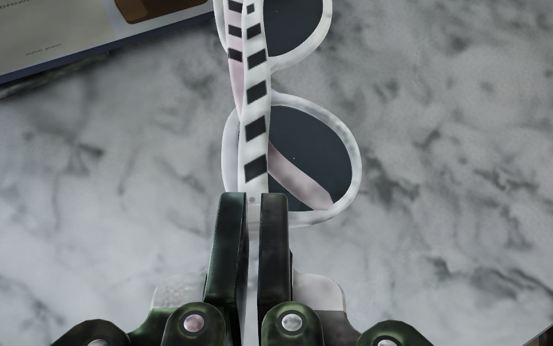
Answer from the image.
Query: How far does the spot at (139, 332) lie from the point of view of this shot?
(a) 7.5 centimetres (b) 11.7 centimetres
Result: (b) 11.7 centimetres
Query: Is the spot at (132, 54) more than 60 centimetres from where the picture was taken?
(a) No (b) Yes
Result: (a) No
Query: What's the camera's distance to the spot at (378, 220)?
(a) 30.3 centimetres (b) 14.9 centimetres (c) 21.3 centimetres (d) 10.5 centimetres
Result: (a) 30.3 centimetres
Query: Camera-to-spot at (240, 257) range?
(a) 26.2 centimetres (b) 12.9 centimetres
Result: (b) 12.9 centimetres
Query: I'd like to know the distance between the spot at (132, 54) and the spot at (240, 257).
(a) 22.7 centimetres (b) 14.9 centimetres
Result: (a) 22.7 centimetres
